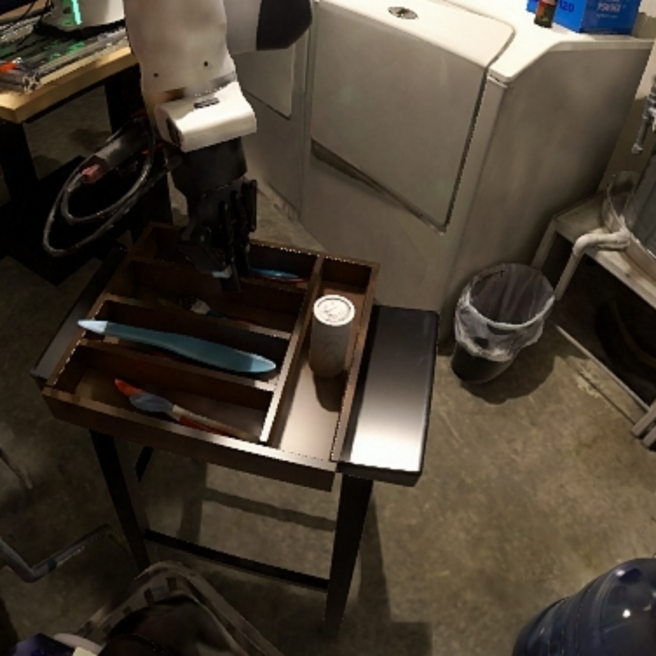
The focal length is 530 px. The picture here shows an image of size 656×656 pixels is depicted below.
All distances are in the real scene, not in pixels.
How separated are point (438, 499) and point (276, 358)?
802 millimetres

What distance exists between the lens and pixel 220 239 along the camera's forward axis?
0.516 metres

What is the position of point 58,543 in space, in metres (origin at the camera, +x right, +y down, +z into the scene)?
(-0.620, 0.494, 1.048)

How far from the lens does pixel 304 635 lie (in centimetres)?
98.3

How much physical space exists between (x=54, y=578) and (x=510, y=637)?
40.45 inches

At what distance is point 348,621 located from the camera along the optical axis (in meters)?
1.010

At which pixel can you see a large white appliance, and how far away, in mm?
(416, 72), 1092 mm

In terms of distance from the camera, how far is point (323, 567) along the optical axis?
1089 millimetres

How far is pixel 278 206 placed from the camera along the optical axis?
1.932 meters

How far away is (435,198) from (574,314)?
800 mm

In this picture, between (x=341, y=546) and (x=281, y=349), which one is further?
(x=341, y=546)

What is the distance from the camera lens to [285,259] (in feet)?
2.196

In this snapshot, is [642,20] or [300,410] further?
[642,20]

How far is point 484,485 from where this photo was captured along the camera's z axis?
1.252 meters

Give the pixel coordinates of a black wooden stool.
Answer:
(382, 438)

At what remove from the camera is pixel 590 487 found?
1.264 m

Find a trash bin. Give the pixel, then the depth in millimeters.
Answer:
[524,295], 1470 millimeters

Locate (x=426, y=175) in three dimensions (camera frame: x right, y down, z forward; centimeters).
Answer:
(23.4, -36.3, 121.8)

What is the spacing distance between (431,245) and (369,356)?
771 mm

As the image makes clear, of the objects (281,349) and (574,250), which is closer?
(281,349)
